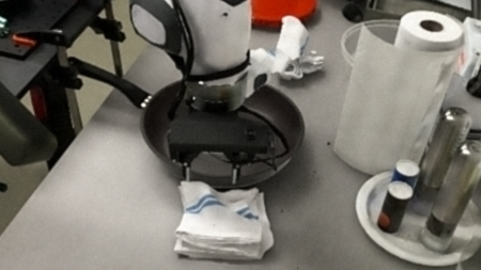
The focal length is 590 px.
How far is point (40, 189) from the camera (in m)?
1.036
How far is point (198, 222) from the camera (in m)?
0.979
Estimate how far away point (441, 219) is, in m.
0.964
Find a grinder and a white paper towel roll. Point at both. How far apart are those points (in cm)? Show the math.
Grinder: at (449, 213), depth ≈ 95.1 cm
White paper towel roll: at (379, 96), depth ≈ 102.2 cm
Offset in the image plane ≈ 22.3 cm
Depth offset = 102.2 - 95.1 = 7.1 cm
Total distance = √(offset in the image plane² + depth offset²) = √(22.3² + 7.1²) = 23.4 cm
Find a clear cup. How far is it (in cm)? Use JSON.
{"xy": [479, 265], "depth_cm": 90.1}
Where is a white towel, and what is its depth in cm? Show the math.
Position in the image: (244, 229)
Opposite edges: (183, 219), (269, 222)
Apparent span = √((269 - 183)² + (222 - 219)²) = 86 px
Actual span ≈ 14.5 cm
Depth = focal length · actual span / apparent span = 590 · 14.5 / 86 = 99.5 cm
